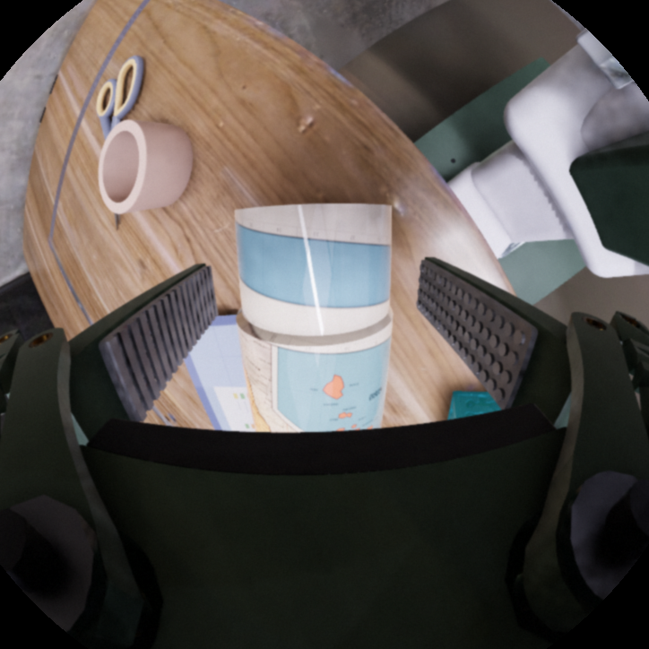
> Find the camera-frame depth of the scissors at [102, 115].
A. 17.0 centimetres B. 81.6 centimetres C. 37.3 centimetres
A
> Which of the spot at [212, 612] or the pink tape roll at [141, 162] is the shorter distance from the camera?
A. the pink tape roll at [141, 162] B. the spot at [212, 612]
B
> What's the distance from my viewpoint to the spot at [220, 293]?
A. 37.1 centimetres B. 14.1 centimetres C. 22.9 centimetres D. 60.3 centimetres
C
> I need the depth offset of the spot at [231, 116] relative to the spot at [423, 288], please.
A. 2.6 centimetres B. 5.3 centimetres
B
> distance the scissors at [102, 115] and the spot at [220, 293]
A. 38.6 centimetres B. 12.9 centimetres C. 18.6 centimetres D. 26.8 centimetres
D
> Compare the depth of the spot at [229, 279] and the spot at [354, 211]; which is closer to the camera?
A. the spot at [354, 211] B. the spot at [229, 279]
A
